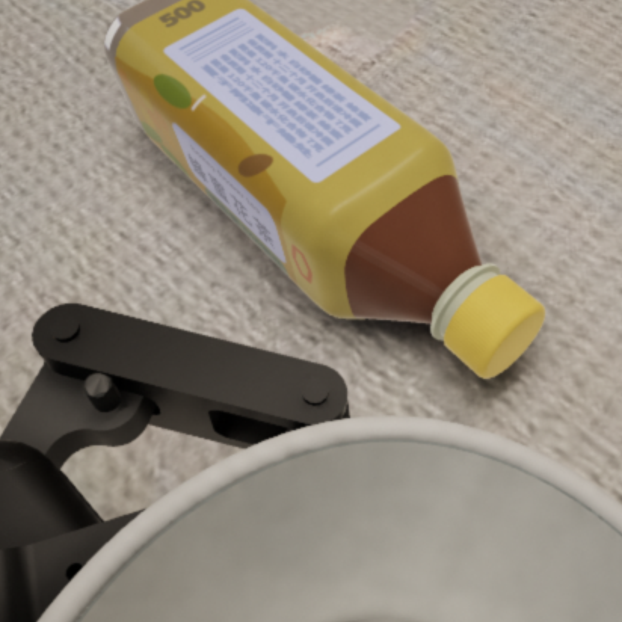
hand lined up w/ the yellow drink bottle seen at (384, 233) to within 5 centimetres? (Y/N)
Y.
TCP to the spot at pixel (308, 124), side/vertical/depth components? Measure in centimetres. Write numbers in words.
Two centimetres left, one centimetre up, seventeen centimetres forward.
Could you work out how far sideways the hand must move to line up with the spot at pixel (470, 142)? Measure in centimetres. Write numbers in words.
Four centimetres right.
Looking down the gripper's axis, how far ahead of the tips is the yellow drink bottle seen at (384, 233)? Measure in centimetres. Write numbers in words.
Fourteen centimetres.
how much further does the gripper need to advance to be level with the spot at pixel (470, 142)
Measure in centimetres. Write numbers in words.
Twenty-four centimetres.
